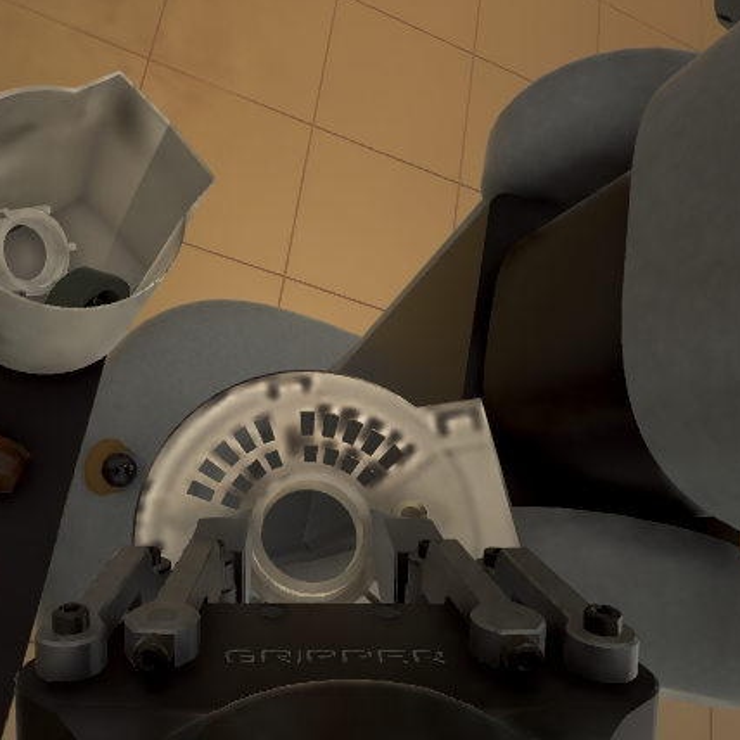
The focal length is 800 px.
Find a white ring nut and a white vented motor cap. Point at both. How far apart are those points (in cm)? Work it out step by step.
White ring nut: at (47, 229), depth ≈ 41.5 cm
White vented motor cap: at (469, 472), depth ≈ 24.2 cm
Difference across the image ≈ 20.9 cm
Depth difference = 41.5 - 24.2 = 17.3 cm
Total distance = sqrt(difference across the image^2 + depth difference^2) = sqrt(20.9^2 + 17.3^2) = 27.1 cm
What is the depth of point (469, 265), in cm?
39.1
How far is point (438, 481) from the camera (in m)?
0.241
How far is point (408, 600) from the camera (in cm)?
16.5
